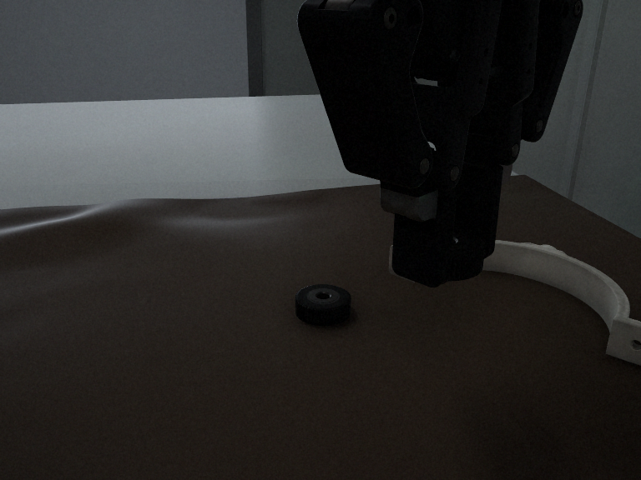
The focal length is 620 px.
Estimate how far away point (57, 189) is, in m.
0.543
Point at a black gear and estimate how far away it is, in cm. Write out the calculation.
Pixel: (325, 305)
Opposite edges: (295, 305), (350, 305)
Size in the image = 350 - 295 = 55 px
Real size: about 3.0 cm
Distance = focal length * real size / size in the image = 620 * 3.0 / 55 = 33.8 cm
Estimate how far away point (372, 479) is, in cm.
22.8
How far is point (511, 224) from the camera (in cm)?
46.6
